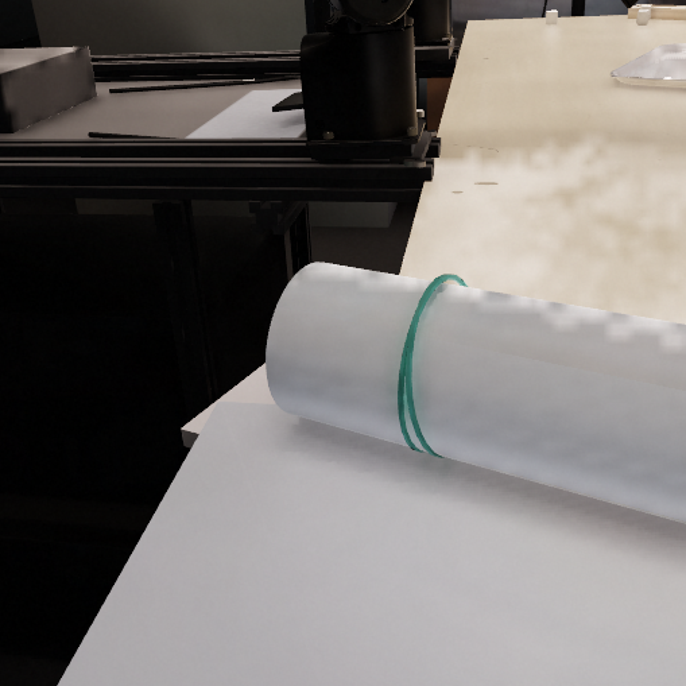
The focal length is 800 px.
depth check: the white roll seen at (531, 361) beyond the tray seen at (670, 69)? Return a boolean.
false
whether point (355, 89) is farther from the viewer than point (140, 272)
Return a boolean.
false
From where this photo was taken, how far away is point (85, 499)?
approx. 111 centimetres
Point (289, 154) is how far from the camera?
approx. 74 centimetres
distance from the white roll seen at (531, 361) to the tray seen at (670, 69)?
approx. 88 centimetres
